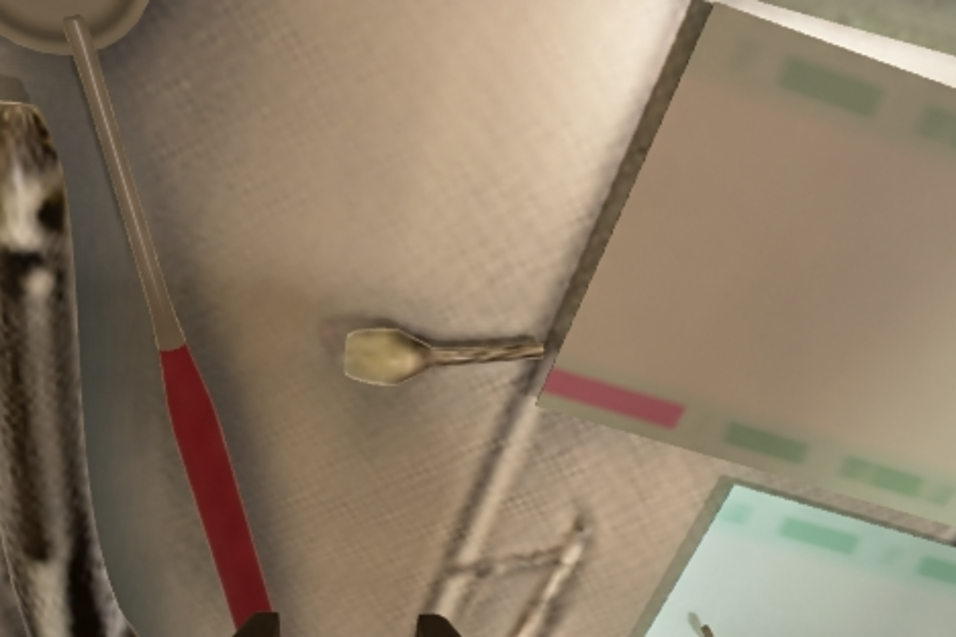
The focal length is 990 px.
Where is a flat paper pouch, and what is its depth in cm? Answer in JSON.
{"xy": [726, 321], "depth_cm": 12.1}
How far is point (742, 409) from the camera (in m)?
0.127
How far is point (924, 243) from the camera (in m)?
0.116
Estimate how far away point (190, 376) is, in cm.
12.3
